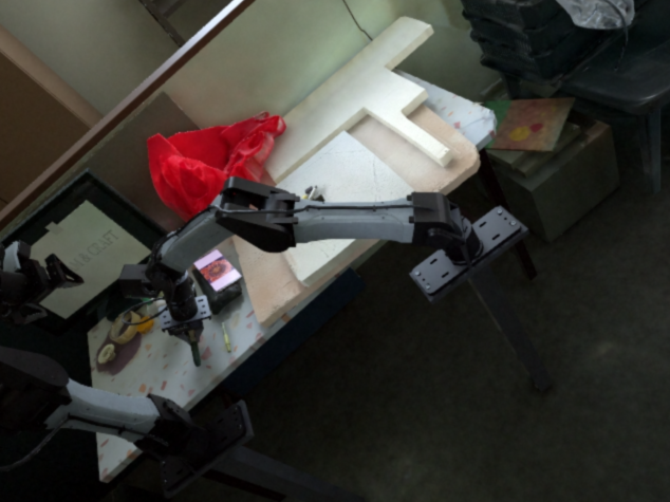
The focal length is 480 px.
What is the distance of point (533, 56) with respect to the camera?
1.29 m

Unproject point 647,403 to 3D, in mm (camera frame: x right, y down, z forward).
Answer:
(756, 369, 1162)

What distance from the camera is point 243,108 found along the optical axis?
1.36 metres

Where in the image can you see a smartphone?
(219, 278)

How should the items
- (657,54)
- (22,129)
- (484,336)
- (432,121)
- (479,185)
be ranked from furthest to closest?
(22,129) > (479,185) > (484,336) > (657,54) > (432,121)

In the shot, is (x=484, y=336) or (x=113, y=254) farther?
(x=484, y=336)

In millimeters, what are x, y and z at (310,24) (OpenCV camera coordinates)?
(-69, -626, 1326)

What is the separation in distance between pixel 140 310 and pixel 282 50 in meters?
0.82

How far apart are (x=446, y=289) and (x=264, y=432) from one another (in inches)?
43.79

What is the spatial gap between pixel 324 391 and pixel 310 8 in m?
1.20

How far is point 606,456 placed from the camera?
114.5 centimetres

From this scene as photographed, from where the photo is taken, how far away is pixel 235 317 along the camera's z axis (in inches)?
43.13

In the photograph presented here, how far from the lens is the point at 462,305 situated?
5.141ft

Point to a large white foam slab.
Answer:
(311, 134)

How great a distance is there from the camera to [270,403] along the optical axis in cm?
174.9

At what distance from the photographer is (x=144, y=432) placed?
81.3 centimetres

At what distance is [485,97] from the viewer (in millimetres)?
1740

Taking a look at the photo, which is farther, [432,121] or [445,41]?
[445,41]

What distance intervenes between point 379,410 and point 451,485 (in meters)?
0.31
